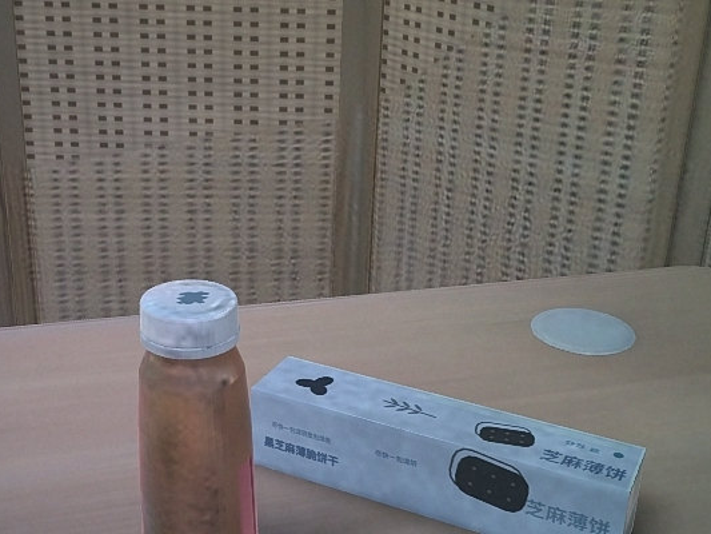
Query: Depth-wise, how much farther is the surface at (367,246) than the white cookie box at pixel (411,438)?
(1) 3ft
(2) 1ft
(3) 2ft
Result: 1
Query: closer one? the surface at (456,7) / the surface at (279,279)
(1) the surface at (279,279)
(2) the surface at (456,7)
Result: 2
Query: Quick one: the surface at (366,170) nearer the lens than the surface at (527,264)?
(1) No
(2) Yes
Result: 1
